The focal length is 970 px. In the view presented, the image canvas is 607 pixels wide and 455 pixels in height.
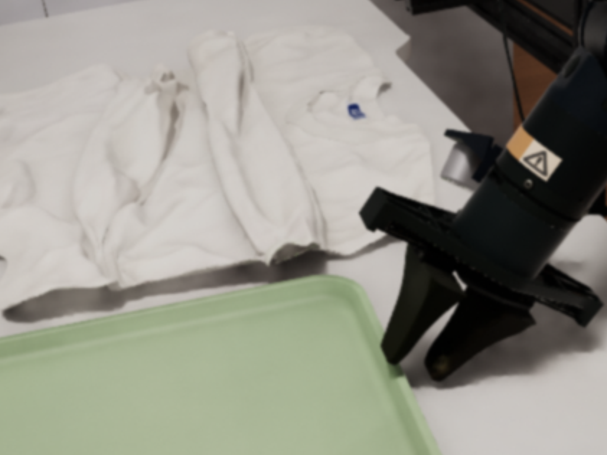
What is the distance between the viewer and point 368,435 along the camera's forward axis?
57.4 cm

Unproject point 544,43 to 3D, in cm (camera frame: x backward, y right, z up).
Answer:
(-108.1, 26.3, 20.1)

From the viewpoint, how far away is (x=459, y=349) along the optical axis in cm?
58.9

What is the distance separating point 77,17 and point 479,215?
1036 mm

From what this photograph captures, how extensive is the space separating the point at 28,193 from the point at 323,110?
302mm

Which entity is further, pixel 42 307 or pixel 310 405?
pixel 42 307

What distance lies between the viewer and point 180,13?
1.39 m

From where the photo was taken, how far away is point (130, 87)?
1.07 meters

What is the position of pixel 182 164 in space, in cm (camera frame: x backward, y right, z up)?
(-91.9, -11.5, 5.9)

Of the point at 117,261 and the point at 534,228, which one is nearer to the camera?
the point at 534,228

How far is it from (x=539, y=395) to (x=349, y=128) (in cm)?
41.9

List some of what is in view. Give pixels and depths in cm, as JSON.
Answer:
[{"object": "white garment", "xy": [322, 138], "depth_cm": 93.2}, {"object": "green tray", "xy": [100, 442], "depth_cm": 59.4}]

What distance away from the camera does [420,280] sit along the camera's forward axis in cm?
56.0

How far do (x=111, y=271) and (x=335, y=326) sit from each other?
196 millimetres

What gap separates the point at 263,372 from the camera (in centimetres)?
63.8

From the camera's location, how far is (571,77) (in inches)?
20.57

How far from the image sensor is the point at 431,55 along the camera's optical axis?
1708mm
